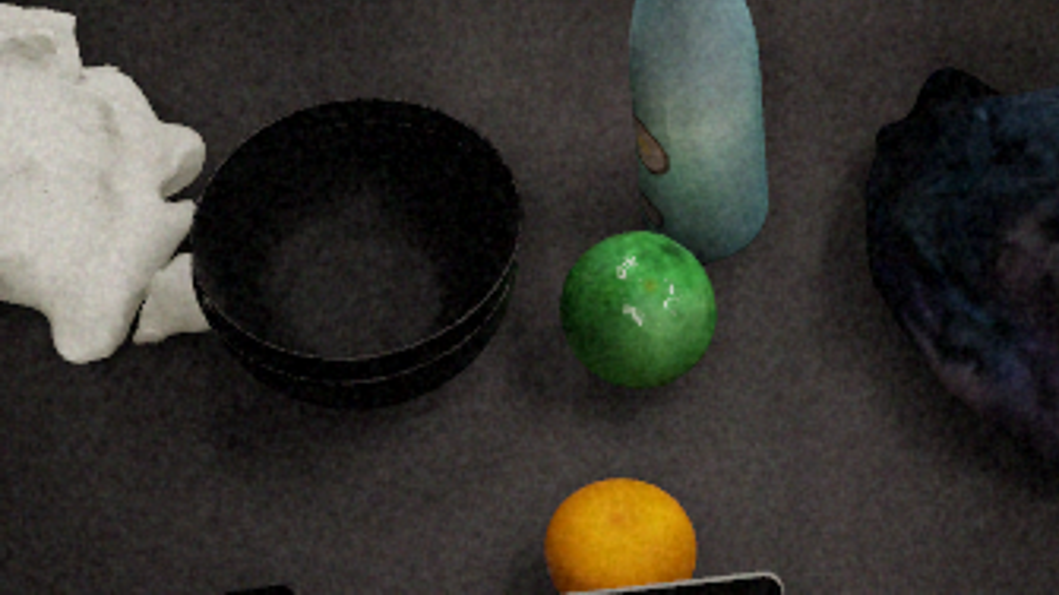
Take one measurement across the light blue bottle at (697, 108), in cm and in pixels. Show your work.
Actual size ≈ 6.7 cm
Edges: (632, 114), (761, 104)
Size in pixels = sqrt((761 - 632)^2 + (114 - 104)^2) = 129 px
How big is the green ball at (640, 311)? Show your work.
Actual size ≈ 8.3 cm
Edges: (582, 253), (695, 366)
Size in pixels = sqrt((695 - 582)^2 + (366 - 253)^2) = 160 px
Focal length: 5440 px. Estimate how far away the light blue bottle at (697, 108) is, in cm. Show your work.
Distance = focal length * actual size / size in pixels = 5440 * 6.7 / 129 = 282.5 cm
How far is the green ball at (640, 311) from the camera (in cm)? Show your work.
Distance = focal length * actual size / size in pixels = 5440 * 8.3 / 160 = 282.2 cm
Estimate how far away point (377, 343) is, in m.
2.866
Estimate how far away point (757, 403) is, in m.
2.864
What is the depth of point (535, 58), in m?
3.020
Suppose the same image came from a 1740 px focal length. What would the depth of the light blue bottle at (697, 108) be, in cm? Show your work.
Distance = focal length * actual size / size in pixels = 1740 * 6.7 / 129 = 90.4 cm
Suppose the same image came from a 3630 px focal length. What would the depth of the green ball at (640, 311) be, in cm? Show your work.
Distance = focal length * actual size / size in pixels = 3630 * 8.3 / 160 = 188.3 cm
